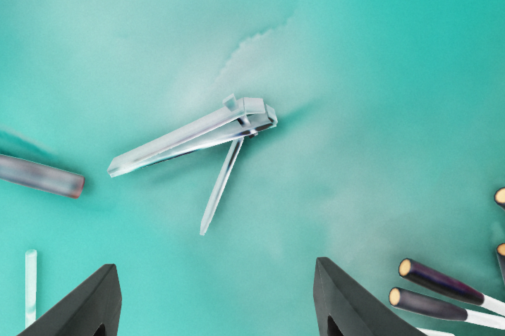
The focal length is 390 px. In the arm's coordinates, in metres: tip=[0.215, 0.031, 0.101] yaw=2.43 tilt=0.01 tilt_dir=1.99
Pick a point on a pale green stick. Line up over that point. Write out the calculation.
Pale green stick: pixel (30, 300)
Spot straight below the gripper: (217, 196)
Gap right in the image ~ -0.076 m
Gap up in the image ~ -0.045 m
Image right, in the arm's axes = (cos(yaw), sin(yaw)) = (cos(2.43), sin(2.43)) = (-0.757, 0.653)
Image up, in the arm's axes = (-sin(yaw), cos(yaw)) = (-0.653, -0.757)
Move = gap right * image right + gap up * image up = -0.076 * (-0.757, 0.653) + (-0.045) * (-0.653, -0.757) = (0.087, -0.016) m
Target = tip + move = (0.215, 0.031) + (0.087, -0.016) = (0.302, 0.015) m
Length of the move = sqrt(0.087**2 + (-0.016)**2) = 0.088 m
Lined up to begin with (within 0.02 m)? 0.088 >= 0.02, so no
